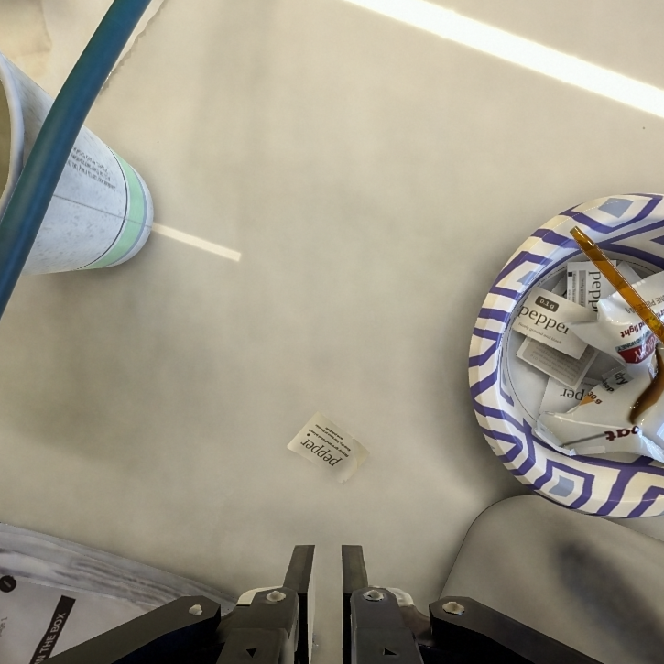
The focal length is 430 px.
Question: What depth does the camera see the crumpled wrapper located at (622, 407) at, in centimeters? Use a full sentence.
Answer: The estimated depth of the crumpled wrapper located at (622, 407) from the camera is 21.0 centimeters.

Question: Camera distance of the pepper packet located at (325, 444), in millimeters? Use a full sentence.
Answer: Measured from the camera, the pepper packet located at (325, 444) is 239 millimeters away.

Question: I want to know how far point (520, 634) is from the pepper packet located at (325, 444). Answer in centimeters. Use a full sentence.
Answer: The actual distance between point (520, 634) and the pepper packet located at (325, 444) is close to 15.5 centimeters.

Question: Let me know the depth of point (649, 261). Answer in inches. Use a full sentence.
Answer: From the viewpoint of this photo, point (649, 261) is 8.6 inches away.

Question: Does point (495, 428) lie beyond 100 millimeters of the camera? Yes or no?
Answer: Yes.

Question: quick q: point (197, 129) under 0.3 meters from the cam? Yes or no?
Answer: Yes.

